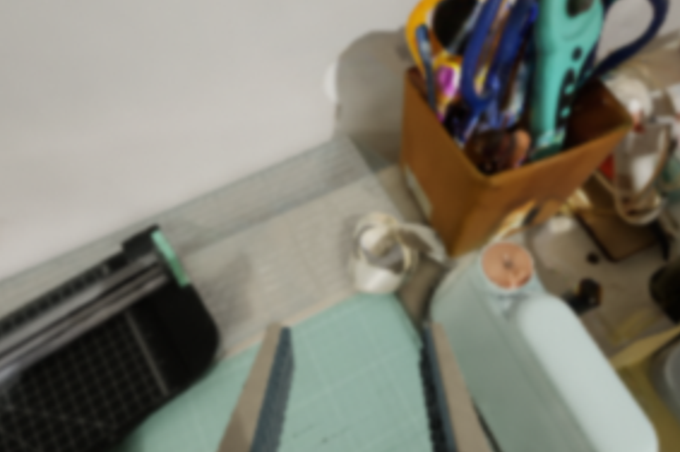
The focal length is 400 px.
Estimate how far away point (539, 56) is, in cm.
28.3
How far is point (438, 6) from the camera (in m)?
0.247
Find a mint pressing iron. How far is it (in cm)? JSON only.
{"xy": [553, 438], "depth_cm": 24.2}
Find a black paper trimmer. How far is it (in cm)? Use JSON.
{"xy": [116, 328], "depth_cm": 33.3}
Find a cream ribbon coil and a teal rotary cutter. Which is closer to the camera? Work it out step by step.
Cream ribbon coil: at (368, 282), depth ≈ 35.1 cm
Teal rotary cutter: at (563, 15), depth ≈ 26.4 cm
Compare the depths: 26.4 < 35.1
Closer to the camera: teal rotary cutter
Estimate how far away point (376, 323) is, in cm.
34.6
